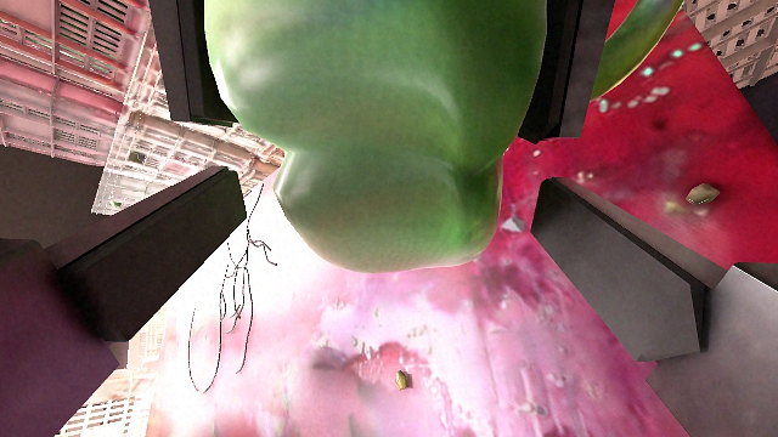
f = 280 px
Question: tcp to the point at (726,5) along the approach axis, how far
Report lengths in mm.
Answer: Estimated 279 millimeters.

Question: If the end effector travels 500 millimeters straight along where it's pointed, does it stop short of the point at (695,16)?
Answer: no

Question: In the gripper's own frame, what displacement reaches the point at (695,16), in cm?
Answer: In the end effector's own frame, reaching the point at (695,16) takes a move of 31 centimeters to the right, 8 centimeters up and 28 centimeters forward.

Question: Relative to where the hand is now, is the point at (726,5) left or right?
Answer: Right for the point at (726,5).

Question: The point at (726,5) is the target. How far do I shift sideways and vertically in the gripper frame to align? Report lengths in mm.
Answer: Go 328 millimeters to the right and 84 millimeters up.

